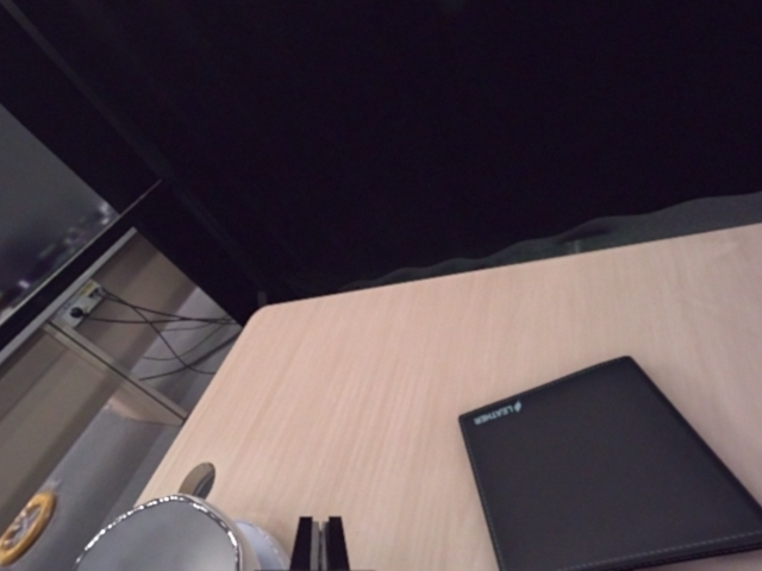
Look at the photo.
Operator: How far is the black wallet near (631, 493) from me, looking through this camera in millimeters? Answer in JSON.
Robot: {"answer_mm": 186}
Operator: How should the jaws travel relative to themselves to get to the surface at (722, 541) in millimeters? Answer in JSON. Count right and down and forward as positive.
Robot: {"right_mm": 164, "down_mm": 24, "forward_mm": 30}
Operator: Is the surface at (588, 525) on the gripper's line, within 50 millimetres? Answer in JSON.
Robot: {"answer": false}
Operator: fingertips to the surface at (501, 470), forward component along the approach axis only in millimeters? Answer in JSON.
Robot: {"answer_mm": 96}
